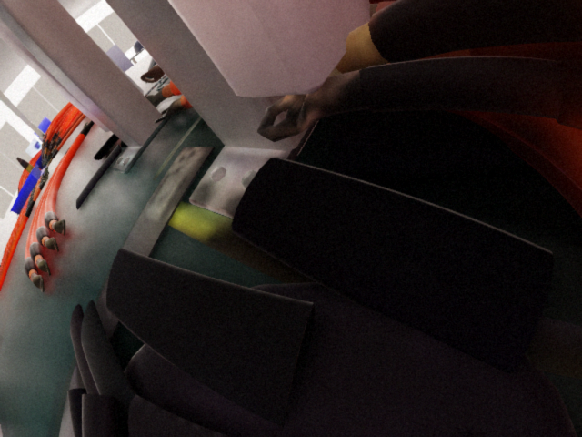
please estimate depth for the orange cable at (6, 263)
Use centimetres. 42.8 centimetres
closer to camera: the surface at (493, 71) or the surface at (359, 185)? The surface at (493, 71)
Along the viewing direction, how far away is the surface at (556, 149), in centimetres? 3.1 centimetres
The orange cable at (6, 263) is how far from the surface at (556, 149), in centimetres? 103.8 centimetres
